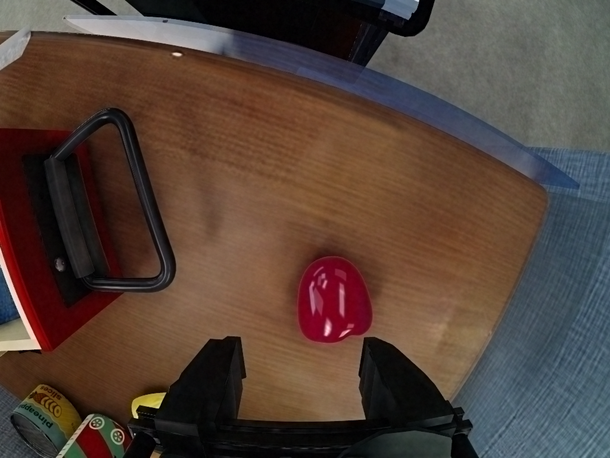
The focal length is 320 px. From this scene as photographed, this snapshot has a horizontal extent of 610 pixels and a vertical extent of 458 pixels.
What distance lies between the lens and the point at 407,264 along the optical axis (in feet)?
0.63

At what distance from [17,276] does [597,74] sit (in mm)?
1554

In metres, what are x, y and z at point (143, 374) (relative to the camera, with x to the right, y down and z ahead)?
(-0.129, 0.117, 0.211)

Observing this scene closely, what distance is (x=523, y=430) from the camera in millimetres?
186

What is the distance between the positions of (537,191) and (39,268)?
0.31m

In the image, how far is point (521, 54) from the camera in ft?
2.45

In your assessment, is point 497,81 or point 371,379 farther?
point 497,81

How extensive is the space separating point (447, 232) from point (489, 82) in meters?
0.87

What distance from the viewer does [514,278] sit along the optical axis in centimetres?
19.5

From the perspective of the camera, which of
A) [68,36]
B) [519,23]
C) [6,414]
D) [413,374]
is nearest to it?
[413,374]

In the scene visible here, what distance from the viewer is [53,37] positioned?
155 millimetres

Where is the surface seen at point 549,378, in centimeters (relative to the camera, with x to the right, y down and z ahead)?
(20.2, 12.3, 18.4)

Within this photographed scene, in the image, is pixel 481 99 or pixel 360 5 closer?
pixel 360 5

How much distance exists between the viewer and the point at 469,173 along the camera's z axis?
180 mm

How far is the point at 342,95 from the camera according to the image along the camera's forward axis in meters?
0.17

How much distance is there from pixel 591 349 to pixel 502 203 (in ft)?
0.46

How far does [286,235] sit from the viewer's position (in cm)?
18.8
